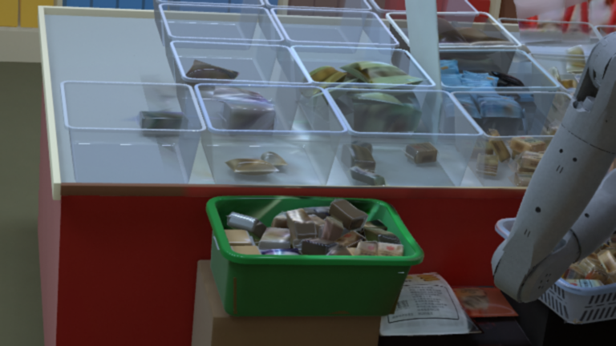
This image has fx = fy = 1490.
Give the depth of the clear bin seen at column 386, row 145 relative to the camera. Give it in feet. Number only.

10.6

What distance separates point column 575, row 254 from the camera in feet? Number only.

9.2

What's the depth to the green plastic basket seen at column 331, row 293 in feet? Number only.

9.9

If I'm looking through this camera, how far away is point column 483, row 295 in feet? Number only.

10.8

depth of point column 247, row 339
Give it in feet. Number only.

10.0

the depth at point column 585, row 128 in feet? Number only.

8.5

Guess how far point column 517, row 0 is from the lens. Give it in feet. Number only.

14.4

